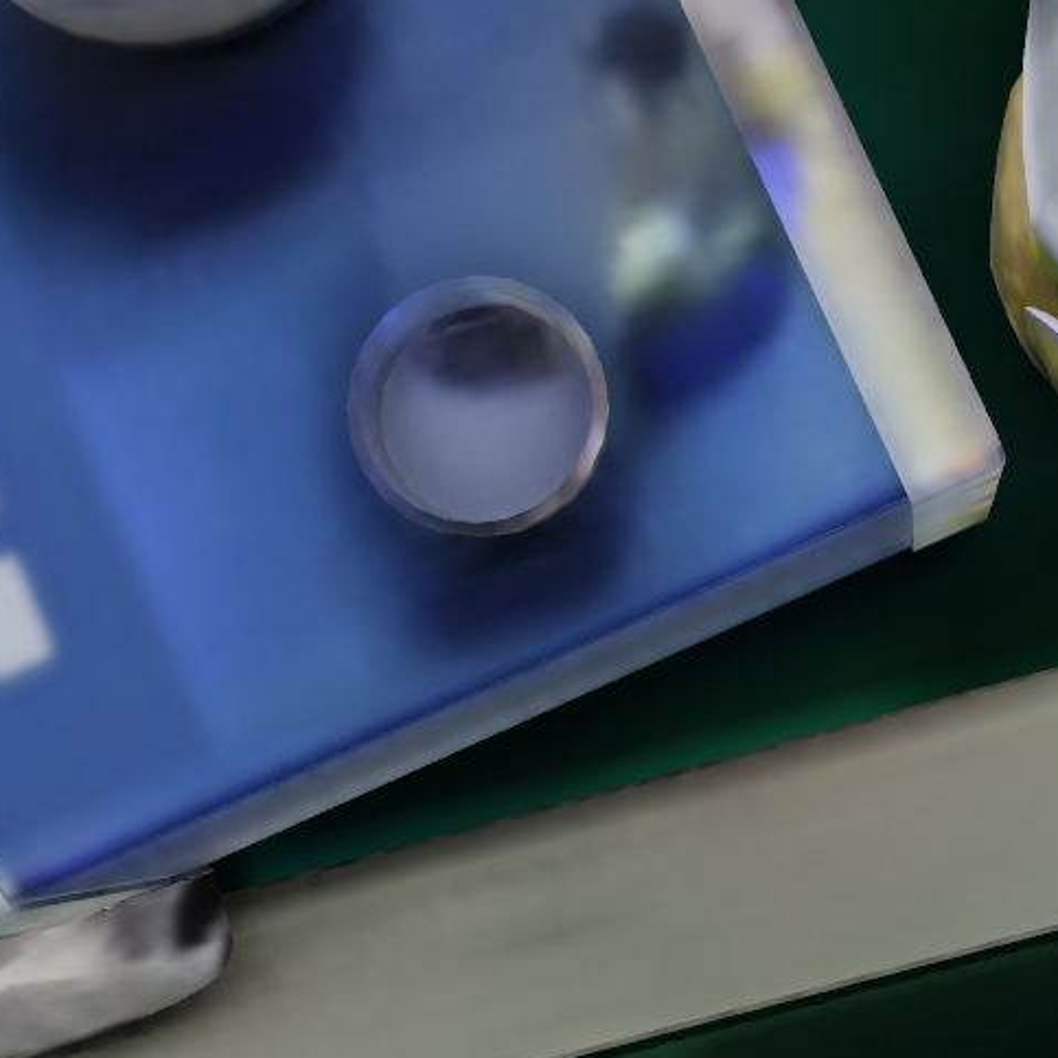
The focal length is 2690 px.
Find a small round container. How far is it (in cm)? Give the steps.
Location: (518, 386)
Edge pixels: (346, 406), (608, 406)
Size in pixels = 608 − 346 = 262 px
Real size ≈ 3.9 cm
Distance = focal length × real size ÷ size in pixels = 2690 × 3.9 ÷ 262 = 40.0 cm
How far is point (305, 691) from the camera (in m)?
0.407
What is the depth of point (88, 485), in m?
0.413
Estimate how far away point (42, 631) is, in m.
0.412
